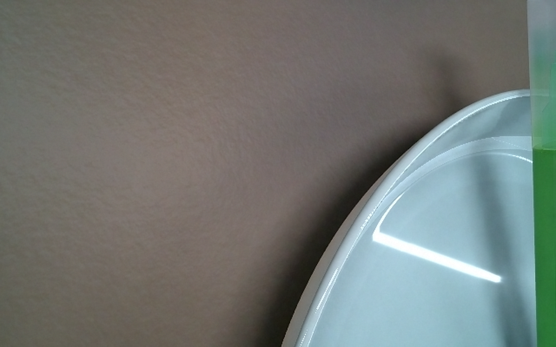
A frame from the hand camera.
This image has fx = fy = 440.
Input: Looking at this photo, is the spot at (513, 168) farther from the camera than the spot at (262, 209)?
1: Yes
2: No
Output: 1
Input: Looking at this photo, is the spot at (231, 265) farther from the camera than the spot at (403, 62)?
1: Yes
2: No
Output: 2
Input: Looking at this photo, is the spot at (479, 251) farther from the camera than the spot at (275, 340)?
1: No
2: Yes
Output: 2
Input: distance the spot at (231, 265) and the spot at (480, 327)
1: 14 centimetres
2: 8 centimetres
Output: 2
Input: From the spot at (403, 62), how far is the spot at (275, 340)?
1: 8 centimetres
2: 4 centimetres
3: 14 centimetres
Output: 1
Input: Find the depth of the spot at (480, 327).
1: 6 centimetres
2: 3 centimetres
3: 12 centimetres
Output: 3
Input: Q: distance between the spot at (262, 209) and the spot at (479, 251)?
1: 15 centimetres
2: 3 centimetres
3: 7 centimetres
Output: 3
